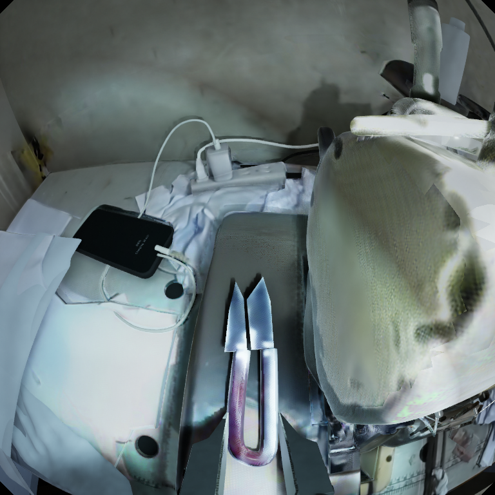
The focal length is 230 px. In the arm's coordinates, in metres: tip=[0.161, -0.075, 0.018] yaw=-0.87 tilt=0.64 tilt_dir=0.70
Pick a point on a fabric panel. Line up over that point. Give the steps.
Fabric panel: at (53, 428)
Where the gripper would land: (252, 410)
Gap right in the picture ≈ -0.207 m
Gap up in the picture ≈ -0.069 m
Picture right, in the arm's axes = (cos(yaw), sin(yaw)) = (cos(-0.87), sin(-0.87)) = (0.645, -0.764)
Picture up, in the arm's axes = (-sin(yaw), cos(yaw)) = (0.764, 0.645)
Move = gap right · picture right + gap up · picture up = -0.207 · (0.645, -0.764) + (-0.069) · (0.764, 0.645) = (-0.186, 0.114) m
Target = tip + move = (0.161, -0.075) + (-0.186, 0.114) = (-0.025, 0.039) m
Length of the move = √((-0.186)² + 0.114²) = 0.218 m
Lined up before moving (within 0.02 m)? 0.218 ≥ 0.02, so no
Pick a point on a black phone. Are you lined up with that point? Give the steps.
Black phone: at (116, 230)
Where the gripper would land: (252, 410)
Gap right in the picture ≈ -0.188 m
Gap up in the picture ≈ 0.203 m
Picture right, in the arm's axes = (cos(yaw), sin(yaw)) = (cos(-0.87), sin(-0.87)) = (0.645, -0.764)
Picture up, in the arm's axes = (-sin(yaw), cos(yaw)) = (0.764, 0.645)
Move = gap right · picture right + gap up · picture up = -0.188 · (0.645, -0.764) + 0.203 · (0.764, 0.645) = (0.034, 0.275) m
Target = tip + move = (0.161, -0.075) + (0.034, 0.275) = (0.195, 0.200) m
Length of the move = √(0.034² + 0.275²) = 0.277 m
Lined up (within 0.02 m)? 0.277 ≥ 0.02, so no
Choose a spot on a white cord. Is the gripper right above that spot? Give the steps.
White cord: at (276, 145)
Where the gripper would land: (252, 410)
Gap right in the picture ≈ 0.039 m
Gap up in the picture ≈ 0.321 m
Picture right, in the arm's axes = (cos(yaw), sin(yaw)) = (cos(-0.87), sin(-0.87)) = (0.645, -0.764)
Picture up, in the arm's axes = (-sin(yaw), cos(yaw)) = (0.764, 0.645)
Move = gap right · picture right + gap up · picture up = 0.039 · (0.645, -0.764) + 0.321 · (0.764, 0.645) = (0.270, 0.177) m
Target = tip + move = (0.161, -0.075) + (0.270, 0.177) = (0.431, 0.102) m
Length of the move = √(0.270² + 0.177²) = 0.323 m
Lined up (within 0.02 m)? 0.323 ≥ 0.02, so no
